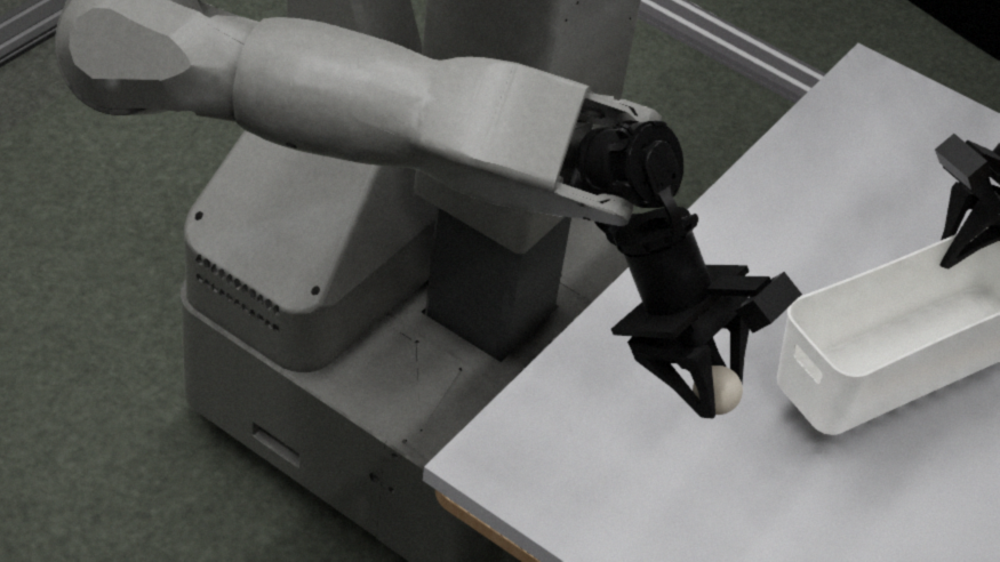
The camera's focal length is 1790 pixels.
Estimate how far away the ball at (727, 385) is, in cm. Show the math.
Actual size ≈ 3.6 cm
Opposite edges: (726, 366), (730, 412)
Size in the image = √((730 - 726)² + (412 - 366)²) = 46 px
Depth = focal length × actual size / size in the image = 1790 × 3.6 / 46 = 140.1 cm
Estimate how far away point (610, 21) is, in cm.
185.8
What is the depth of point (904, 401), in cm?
160.7
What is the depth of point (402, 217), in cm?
212.0
